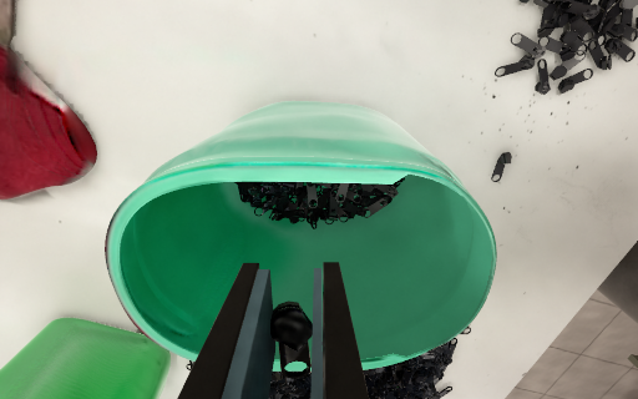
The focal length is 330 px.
Operator: Could you tell me the side and height adjustment to line the gripper up with the black zip slider seen at (551, 44)? Use centimeters.
Robot: 20.6 right / 7.2 up
Operator: How far should the end effector advance along its axis to be level with the black zip slider seen at (551, 44)? Use centimeters. Leave out the unit.
Robot: 23.8
